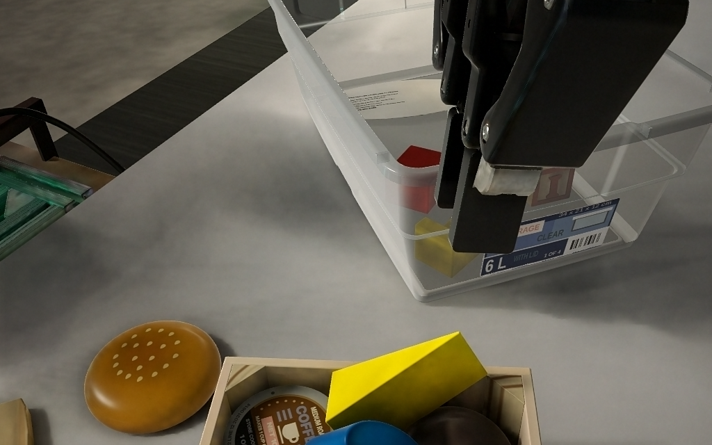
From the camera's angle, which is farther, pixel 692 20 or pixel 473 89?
pixel 692 20

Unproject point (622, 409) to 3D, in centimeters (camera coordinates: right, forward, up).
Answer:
(13.4, 33.6, -9.4)

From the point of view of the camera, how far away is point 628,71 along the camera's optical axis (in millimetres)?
148

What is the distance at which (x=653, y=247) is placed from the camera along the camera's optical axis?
16.88 inches

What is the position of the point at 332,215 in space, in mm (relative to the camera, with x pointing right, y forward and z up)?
(-17, 469, 5)

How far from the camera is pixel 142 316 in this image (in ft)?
1.314

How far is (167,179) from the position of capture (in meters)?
0.512

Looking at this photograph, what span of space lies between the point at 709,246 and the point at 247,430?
317mm

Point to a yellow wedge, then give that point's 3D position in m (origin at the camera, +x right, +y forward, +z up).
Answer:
[375,388], at (0.008, 0.265, -0.066)

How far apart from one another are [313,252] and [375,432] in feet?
0.672

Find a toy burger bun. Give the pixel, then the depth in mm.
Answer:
(158, 382), 341 mm

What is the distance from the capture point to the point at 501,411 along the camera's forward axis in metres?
0.284

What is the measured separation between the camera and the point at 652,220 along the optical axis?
45.0 cm

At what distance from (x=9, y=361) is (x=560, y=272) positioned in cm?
32.7

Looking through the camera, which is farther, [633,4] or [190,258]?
[190,258]

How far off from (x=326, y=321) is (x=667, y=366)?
0.187m

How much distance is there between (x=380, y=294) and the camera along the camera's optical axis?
1.332 ft

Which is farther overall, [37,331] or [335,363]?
[37,331]

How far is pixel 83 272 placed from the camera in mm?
433
